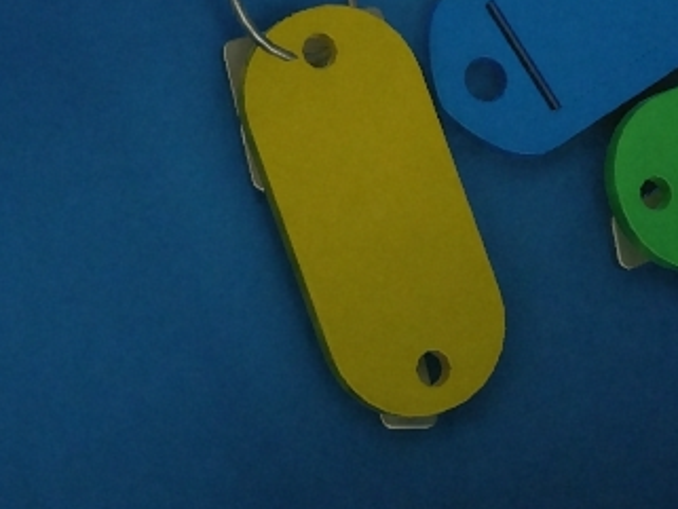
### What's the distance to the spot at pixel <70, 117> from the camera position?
That's 20.5 cm.

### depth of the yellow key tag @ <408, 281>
That's 21.1 cm.

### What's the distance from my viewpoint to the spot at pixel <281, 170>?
The spot at pixel <281, 170> sits about 20.7 cm away.

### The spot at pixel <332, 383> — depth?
21.2 cm, roughly.

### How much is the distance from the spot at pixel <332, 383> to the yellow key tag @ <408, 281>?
It comes to 1.4 cm.

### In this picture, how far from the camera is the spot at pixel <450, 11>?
I'd say 21.8 cm.

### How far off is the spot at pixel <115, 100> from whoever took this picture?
That's 20.7 cm.

